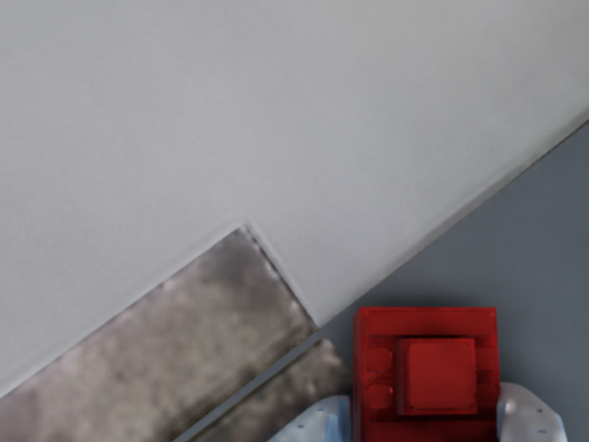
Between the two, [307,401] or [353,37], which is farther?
[353,37]

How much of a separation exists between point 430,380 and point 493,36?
0.108 m

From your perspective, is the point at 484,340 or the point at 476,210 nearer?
the point at 484,340

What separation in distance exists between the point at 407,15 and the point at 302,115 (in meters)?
0.043

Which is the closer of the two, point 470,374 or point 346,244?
point 470,374

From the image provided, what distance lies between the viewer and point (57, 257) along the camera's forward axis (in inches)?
7.74

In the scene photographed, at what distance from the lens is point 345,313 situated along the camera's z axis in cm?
19.3

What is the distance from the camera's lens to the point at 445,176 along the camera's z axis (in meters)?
0.205

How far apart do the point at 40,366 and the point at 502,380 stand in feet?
0.372

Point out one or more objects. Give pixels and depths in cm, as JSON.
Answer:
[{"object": "red toy brick", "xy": [426, 387], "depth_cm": 15.7}]

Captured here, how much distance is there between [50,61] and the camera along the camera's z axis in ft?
0.680

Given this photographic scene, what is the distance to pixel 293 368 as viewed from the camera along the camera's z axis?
19.0cm

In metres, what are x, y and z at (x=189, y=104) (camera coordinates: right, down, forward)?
(-0.028, -0.031, 0.207)

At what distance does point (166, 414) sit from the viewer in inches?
7.45

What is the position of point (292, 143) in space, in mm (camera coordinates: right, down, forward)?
(0, -21, 206)

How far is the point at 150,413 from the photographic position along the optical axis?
0.189m

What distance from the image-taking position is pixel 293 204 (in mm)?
202

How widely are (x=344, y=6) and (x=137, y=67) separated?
0.059 m
